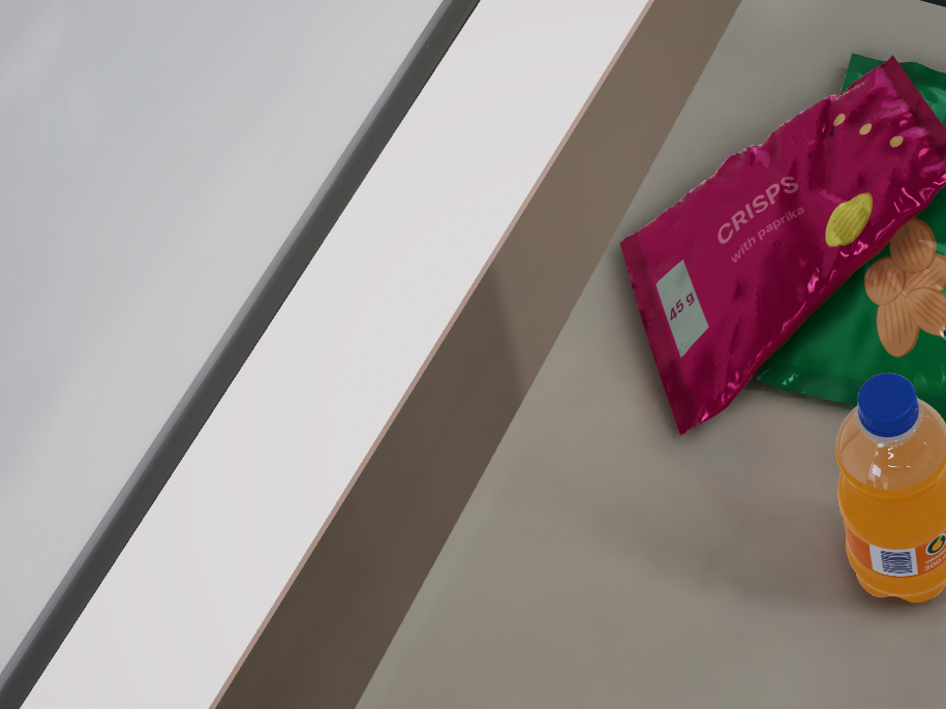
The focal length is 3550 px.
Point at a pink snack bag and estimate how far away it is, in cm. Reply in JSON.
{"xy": [721, 322], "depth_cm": 188.5}
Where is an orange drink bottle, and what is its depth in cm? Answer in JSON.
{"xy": [918, 560], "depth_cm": 176.9}
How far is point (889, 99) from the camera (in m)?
1.92
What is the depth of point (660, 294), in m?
1.91
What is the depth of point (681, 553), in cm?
184.4
